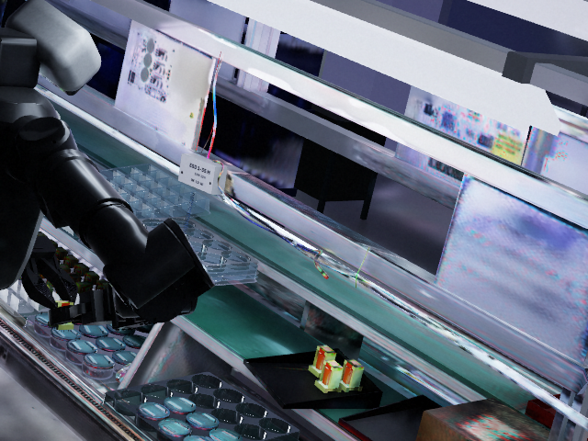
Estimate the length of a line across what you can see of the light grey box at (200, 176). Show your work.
Actual size ≈ 5.6 cm
Opposite edges: (196, 188), (208, 159)
Size in the image = √((208 − 196)² + (188 − 159)²) = 31 px
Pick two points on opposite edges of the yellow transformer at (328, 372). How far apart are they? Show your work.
Actual size ≈ 5.5 cm
Opposite edges: (327, 392), (330, 360)
Size in the image = √((330 − 327)² + (392 − 360)²) = 32 px
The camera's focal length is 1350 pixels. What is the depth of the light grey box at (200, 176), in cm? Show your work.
Depth = focal length × actual size ÷ size in the image = 1350 × 5.6 ÷ 31 = 243.9 cm
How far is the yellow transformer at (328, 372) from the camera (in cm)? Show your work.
Depth = focal length × actual size ÷ size in the image = 1350 × 5.5 ÷ 32 = 232.0 cm
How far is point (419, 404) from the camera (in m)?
2.356
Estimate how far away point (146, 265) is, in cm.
184.1
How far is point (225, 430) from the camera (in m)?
2.447
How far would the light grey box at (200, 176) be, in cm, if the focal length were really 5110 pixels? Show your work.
Depth = focal length × actual size ÷ size in the image = 5110 × 5.6 ÷ 31 = 923.1 cm
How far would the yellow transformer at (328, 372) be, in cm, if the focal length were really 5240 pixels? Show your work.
Depth = focal length × actual size ÷ size in the image = 5240 × 5.5 ÷ 32 = 900.6 cm
